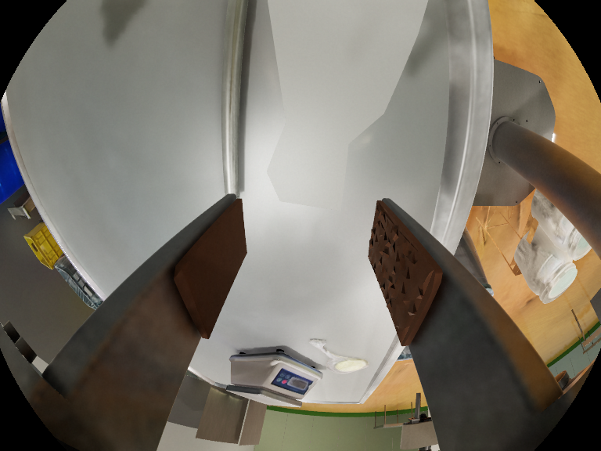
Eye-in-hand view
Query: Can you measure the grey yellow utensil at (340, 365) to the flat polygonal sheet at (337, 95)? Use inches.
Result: 26.5 in.
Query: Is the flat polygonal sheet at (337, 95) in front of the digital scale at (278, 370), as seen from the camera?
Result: Yes.
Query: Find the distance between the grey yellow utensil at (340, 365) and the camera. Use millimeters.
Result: 575 mm.
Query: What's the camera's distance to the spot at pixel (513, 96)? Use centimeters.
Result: 42.8 cm.
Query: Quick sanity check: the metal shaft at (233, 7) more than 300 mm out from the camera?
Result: No.
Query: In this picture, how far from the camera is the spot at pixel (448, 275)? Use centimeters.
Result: 3.7 cm.
